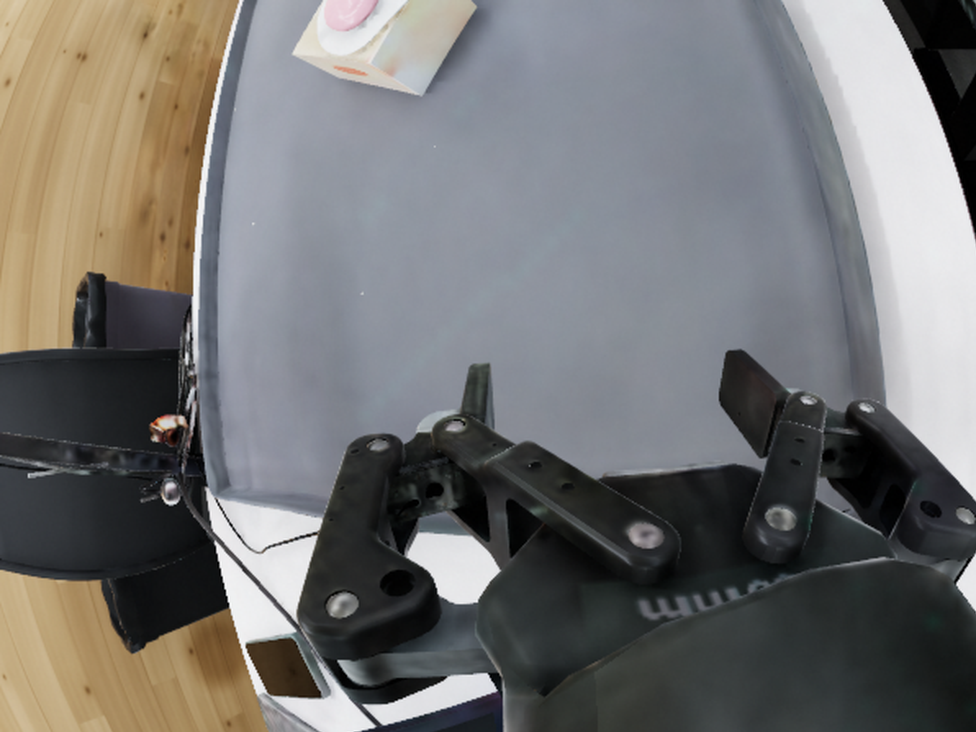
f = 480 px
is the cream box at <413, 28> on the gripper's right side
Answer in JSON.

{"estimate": false}

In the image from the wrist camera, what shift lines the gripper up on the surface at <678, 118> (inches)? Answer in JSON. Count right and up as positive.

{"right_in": 2.5, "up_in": 4.0}

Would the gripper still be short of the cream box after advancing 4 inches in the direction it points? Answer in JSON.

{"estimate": true}

